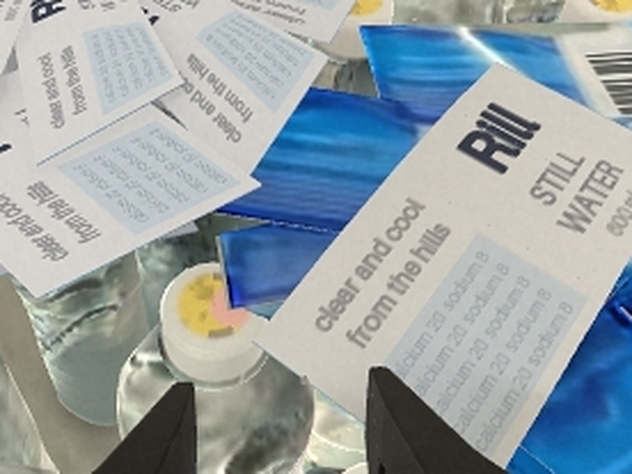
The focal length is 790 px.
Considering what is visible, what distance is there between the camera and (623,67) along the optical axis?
25.4cm

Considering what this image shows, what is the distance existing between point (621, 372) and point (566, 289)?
2.6 cm

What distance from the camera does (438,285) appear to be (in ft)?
0.57

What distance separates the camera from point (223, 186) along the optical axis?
200 mm

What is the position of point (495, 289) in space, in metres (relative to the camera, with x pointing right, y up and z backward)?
(0.038, -0.011, -0.172)

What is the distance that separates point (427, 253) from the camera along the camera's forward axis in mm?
176

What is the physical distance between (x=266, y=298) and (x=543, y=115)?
8.5 centimetres

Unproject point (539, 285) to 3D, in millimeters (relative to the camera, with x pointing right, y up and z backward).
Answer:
(48, -10, -174)

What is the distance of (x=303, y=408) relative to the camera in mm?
237

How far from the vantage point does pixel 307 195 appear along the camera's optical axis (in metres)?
0.21

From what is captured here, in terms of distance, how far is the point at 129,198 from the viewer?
195 millimetres

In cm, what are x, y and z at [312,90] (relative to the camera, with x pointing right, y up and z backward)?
(-0.1, 4.4, -23.2)

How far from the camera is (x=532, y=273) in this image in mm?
175

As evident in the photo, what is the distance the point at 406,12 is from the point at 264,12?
10.6cm

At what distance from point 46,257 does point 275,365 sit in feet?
0.24

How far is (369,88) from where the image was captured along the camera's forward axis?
11.53 inches
